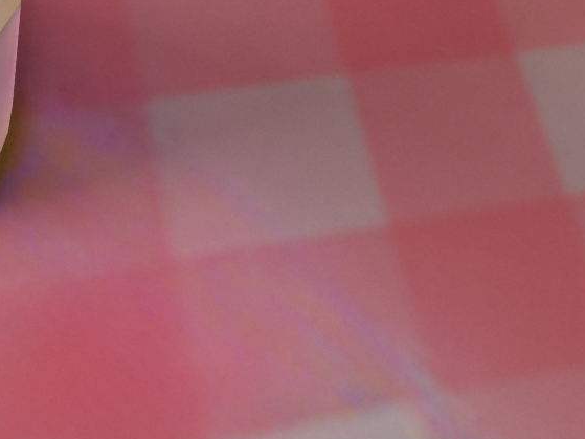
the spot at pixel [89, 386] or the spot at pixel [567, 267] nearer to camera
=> the spot at pixel [89, 386]
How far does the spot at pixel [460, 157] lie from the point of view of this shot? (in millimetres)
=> 182 millimetres
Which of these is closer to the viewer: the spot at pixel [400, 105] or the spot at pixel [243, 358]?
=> the spot at pixel [243, 358]
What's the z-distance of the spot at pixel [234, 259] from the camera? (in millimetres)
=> 161 millimetres
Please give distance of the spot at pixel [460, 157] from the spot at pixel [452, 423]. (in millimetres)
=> 49 millimetres
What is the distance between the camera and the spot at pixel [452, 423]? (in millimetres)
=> 162 millimetres
